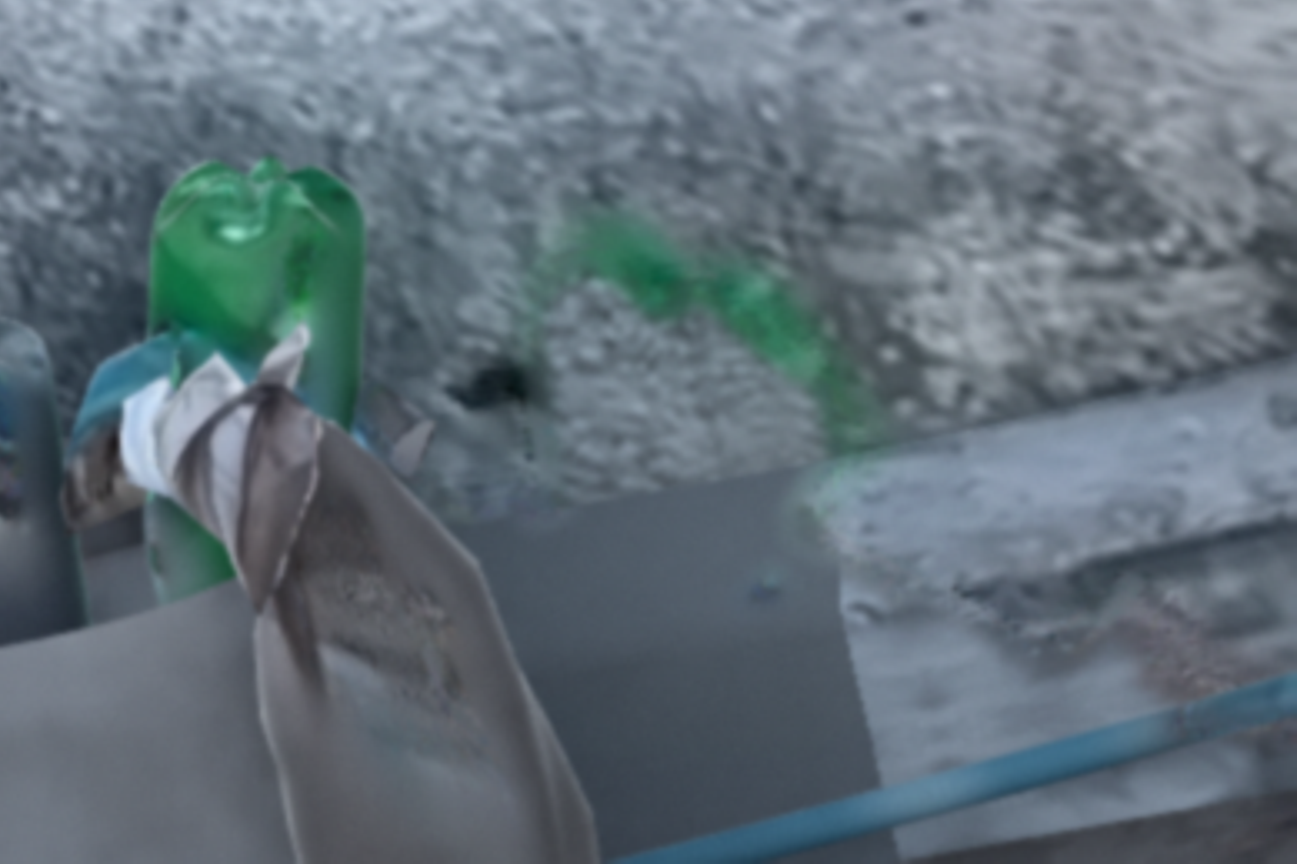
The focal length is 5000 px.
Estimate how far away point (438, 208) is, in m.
2.29
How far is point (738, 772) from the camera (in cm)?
227.4
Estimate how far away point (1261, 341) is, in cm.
220.6
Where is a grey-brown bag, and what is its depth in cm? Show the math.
Pixel: (411, 775)
Endpoints: (257, 676), (483, 573)
Apparent size = sqrt((483 - 257)**2 + (676 - 573)**2) = 248 px
True size ~ 10.0 cm
Depth = focal length * true size / apparent size = 5000 * 10.0 / 248 = 201.6 cm
